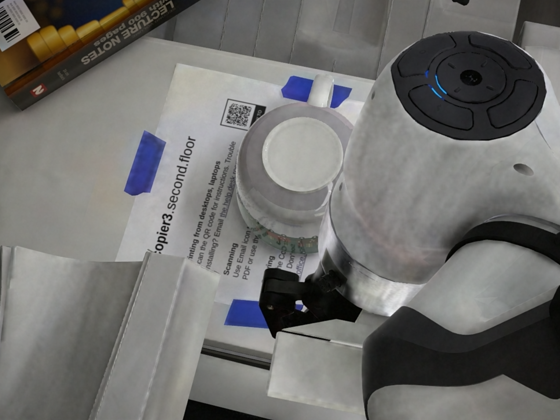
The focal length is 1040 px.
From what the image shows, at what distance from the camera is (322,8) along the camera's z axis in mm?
1084

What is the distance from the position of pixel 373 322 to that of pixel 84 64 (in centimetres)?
49.1

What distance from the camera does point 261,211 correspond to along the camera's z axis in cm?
86.8

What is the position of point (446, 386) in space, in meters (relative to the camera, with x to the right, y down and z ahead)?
(0.069, 0.073, 0.432)

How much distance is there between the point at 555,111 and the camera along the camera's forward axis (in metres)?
0.478

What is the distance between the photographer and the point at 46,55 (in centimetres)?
95.5

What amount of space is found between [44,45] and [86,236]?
0.592 ft

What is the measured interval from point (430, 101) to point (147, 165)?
20.87 inches

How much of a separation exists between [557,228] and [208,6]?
2.226 ft

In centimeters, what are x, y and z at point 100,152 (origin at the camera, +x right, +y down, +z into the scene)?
(-16.7, -5.3, 96.8)

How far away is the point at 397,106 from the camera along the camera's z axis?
0.474m

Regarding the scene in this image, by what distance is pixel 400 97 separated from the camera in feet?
1.557

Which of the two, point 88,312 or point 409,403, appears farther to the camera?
point 88,312

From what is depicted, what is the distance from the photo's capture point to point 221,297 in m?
0.919

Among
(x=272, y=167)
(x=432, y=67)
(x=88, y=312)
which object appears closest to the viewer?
(x=432, y=67)

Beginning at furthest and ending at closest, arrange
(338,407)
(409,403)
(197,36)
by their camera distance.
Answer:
(197,36)
(338,407)
(409,403)

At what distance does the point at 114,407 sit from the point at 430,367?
18.9 centimetres

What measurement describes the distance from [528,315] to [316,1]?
0.738 m

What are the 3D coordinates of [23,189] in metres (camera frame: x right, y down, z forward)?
(-0.235, -0.019, 0.959)

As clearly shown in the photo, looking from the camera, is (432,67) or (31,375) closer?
(432,67)

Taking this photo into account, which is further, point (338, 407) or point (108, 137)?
point (108, 137)

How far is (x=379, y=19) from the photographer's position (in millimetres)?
1072

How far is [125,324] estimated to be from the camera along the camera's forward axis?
0.569 m
